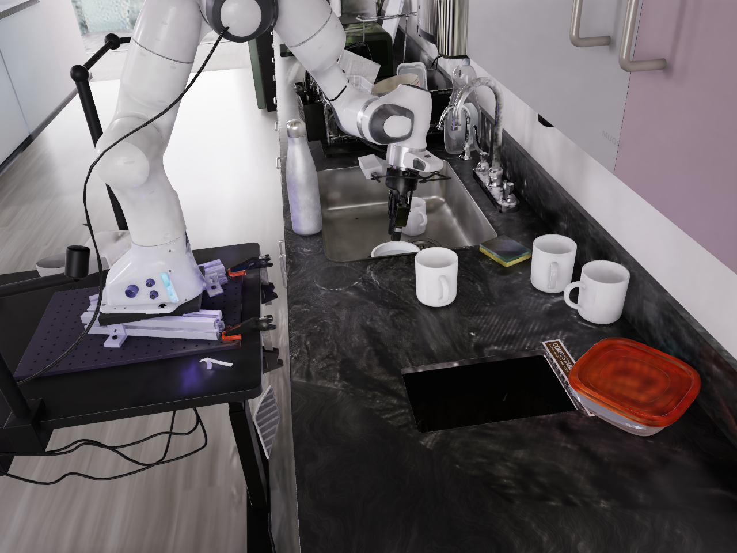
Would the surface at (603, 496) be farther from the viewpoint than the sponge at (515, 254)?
no
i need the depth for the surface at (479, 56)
The depth of the surface at (479, 56) is 0.86 m.
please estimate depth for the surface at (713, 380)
The distance from the camera to the surface at (713, 380) comes out to 0.87 m.
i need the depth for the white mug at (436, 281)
From where the picture was taken, the white mug at (436, 281) is about 1.12 m away.
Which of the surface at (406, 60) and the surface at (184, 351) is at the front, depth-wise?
Depth-wise, of the surface at (406, 60) and the surface at (184, 351), the nearer is the surface at (184, 351).
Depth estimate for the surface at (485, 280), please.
Seen from the camera, the surface at (485, 280) lies at a depth of 1.23 m.
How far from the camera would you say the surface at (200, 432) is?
The surface at (200, 432) appears at a camera distance of 2.10 m.
